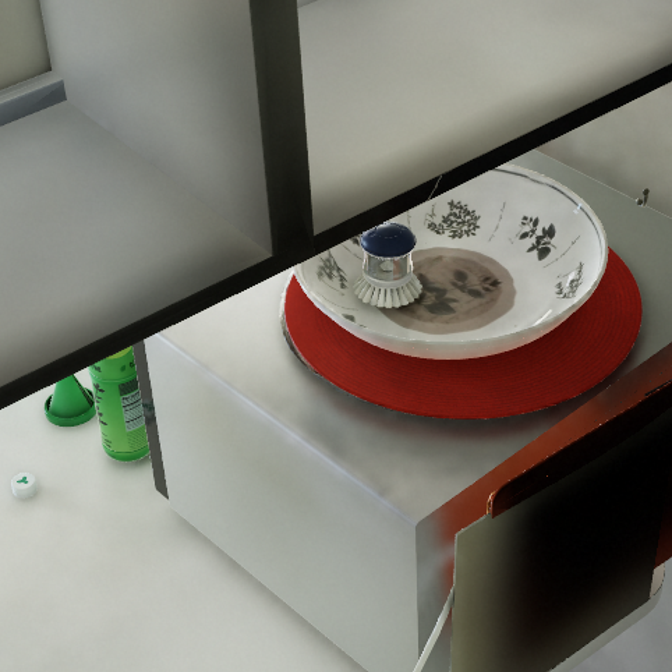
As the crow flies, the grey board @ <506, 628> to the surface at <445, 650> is 7 cm.
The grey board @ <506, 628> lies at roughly 161 cm from the camera.
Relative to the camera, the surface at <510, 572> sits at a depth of 156 cm.
